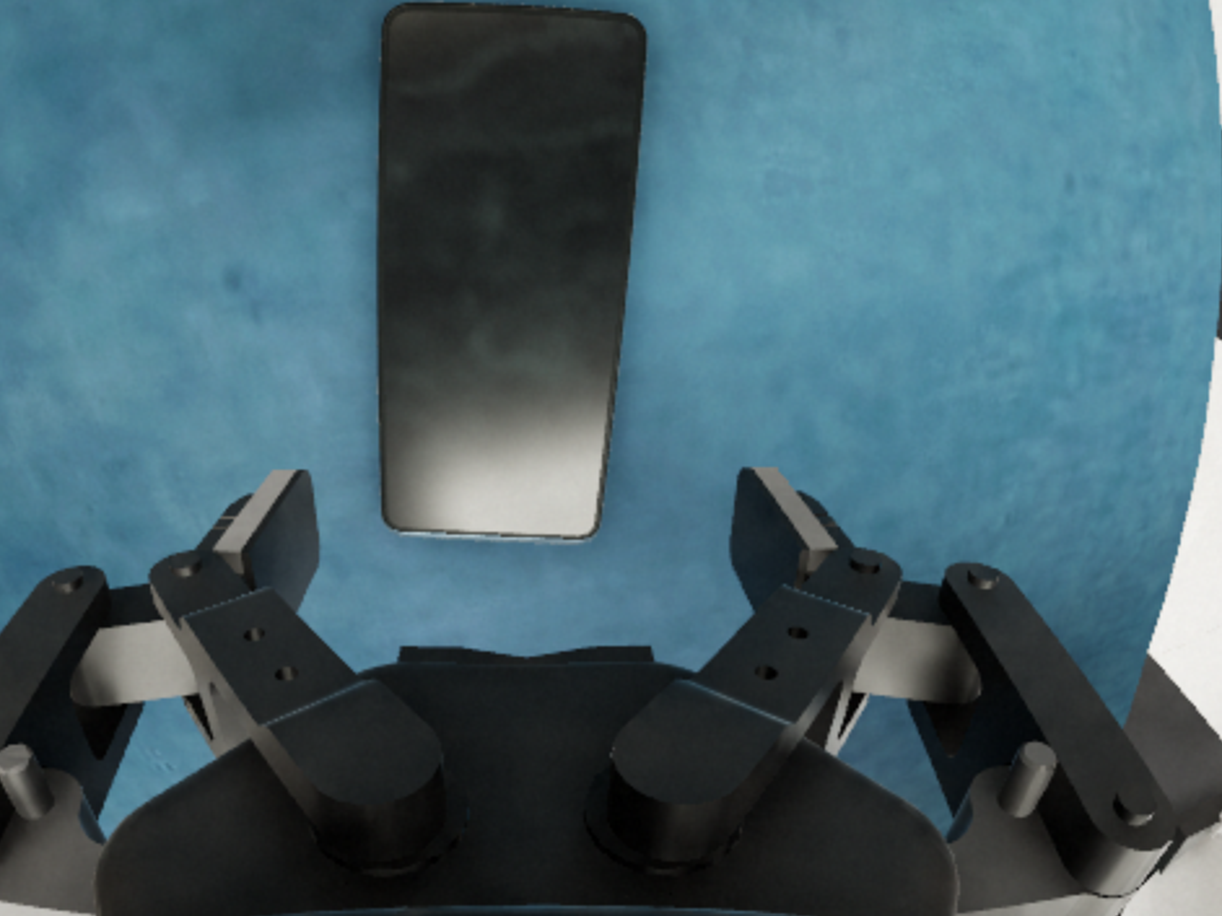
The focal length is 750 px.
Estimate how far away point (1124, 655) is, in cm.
28.8
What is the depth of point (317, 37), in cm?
18.2
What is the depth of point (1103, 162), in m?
0.187
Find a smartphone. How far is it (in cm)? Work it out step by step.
Position in the image: (494, 395)
Edge pixels: (376, 265), (627, 279)
Apparent span = √((627 - 376)² + (279 - 265)²) = 251 px
Actual span ≈ 7.1 cm
Distance from the camera = focal length × actual span / apparent span = 750 × 7.1 / 251 = 21.2 cm
